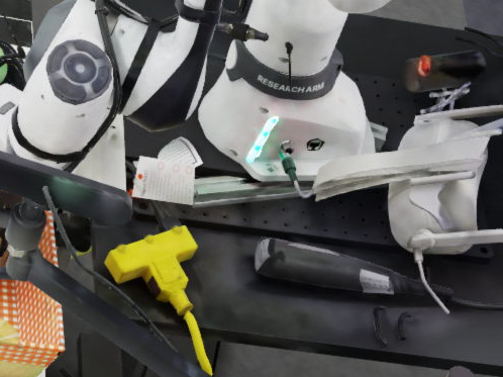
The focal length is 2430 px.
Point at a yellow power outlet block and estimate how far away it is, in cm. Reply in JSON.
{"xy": [164, 268], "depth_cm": 280.0}
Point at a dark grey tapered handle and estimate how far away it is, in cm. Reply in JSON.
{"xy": [306, 267], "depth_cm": 285.4}
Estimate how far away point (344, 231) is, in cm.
294.8
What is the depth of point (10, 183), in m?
2.306
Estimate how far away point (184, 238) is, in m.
2.833
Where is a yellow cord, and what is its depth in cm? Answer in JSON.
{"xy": [192, 322], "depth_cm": 278.2}
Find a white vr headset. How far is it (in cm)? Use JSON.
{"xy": [424, 209], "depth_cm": 283.2}
